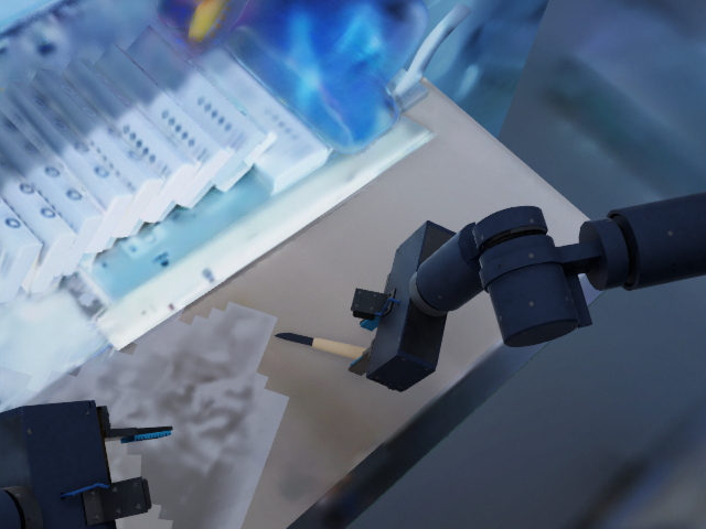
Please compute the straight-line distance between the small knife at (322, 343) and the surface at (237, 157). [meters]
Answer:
Around 0.257 m.
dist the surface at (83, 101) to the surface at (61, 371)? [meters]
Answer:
Around 0.334 m.
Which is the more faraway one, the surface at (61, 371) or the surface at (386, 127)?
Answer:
The surface at (386, 127).
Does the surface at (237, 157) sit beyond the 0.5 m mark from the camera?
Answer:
Yes.
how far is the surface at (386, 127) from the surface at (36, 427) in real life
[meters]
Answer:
Around 0.691 m.
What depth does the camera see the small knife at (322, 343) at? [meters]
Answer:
Around 1.125 m.
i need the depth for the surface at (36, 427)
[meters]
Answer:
Around 0.706 m.
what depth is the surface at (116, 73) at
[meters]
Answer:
Around 1.220 m.
